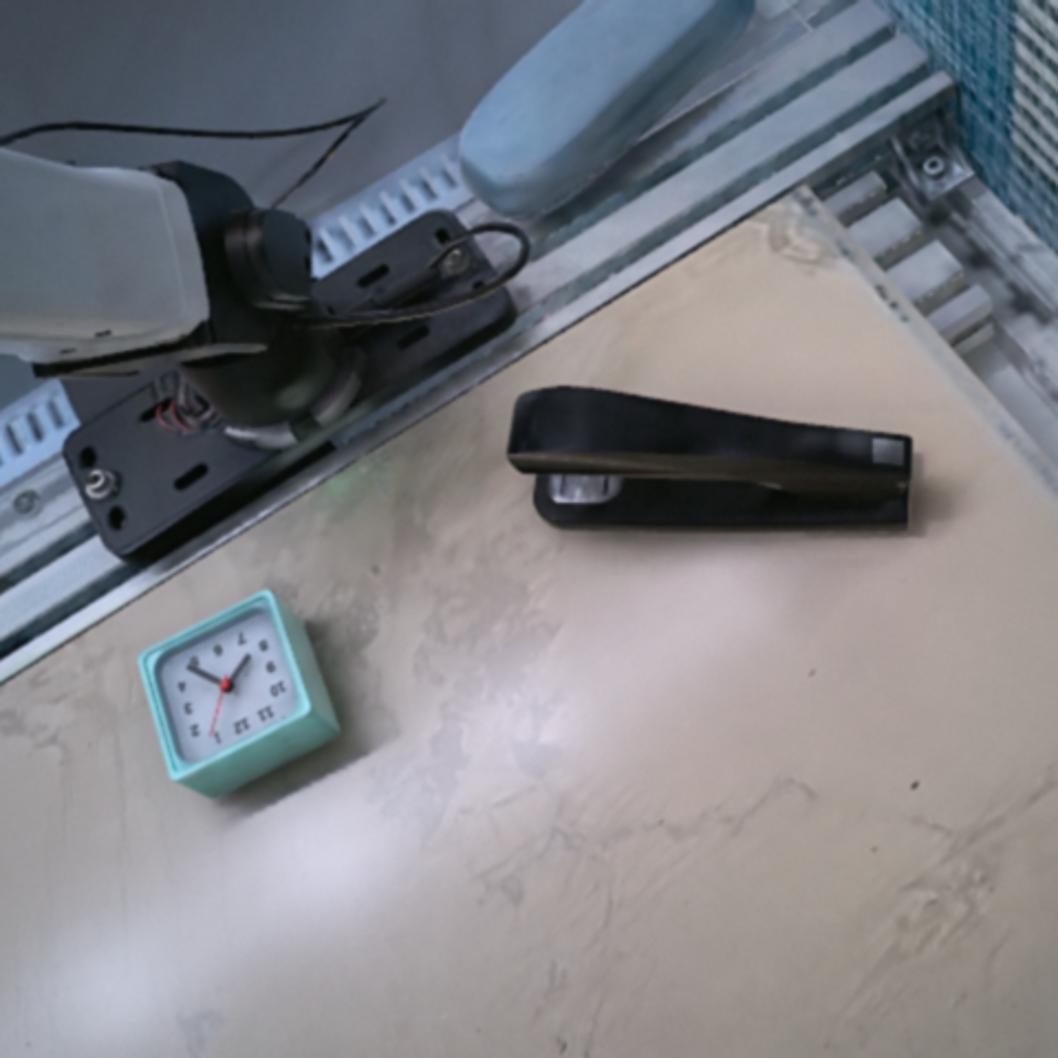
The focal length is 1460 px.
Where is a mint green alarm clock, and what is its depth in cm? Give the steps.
Location: (265, 695)
Opposite edges: (159, 734), (314, 657)
Size in pixels = sqrt((314 - 159)^2 + (734 - 657)^2) = 173 px
Real size: about 6.4 cm
Depth = focal length * real size / size in pixels = 1460 * 6.4 / 173 = 54.0 cm
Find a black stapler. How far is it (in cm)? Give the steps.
Location: (587, 452)
Opposite edges: (507, 456), (912, 468)
Size in pixels = sqrt((912 - 507)^2 + (468 - 456)^2) = 405 px
Real size: about 15.1 cm
Depth = focal length * real size / size in pixels = 1460 * 15.1 / 405 = 54.4 cm
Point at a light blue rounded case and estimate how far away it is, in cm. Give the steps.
Location: (527, 122)
Opposite edges: (551, 31), (645, 132)
Size in pixels = sqrt((645 - 551)^2 + (132 - 31)^2) = 138 px
Real size: about 6.4 cm
Depth = focal length * real size / size in pixels = 1460 * 6.4 / 138 = 67.7 cm
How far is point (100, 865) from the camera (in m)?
0.57
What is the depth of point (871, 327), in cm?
60.9
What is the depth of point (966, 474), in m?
0.57
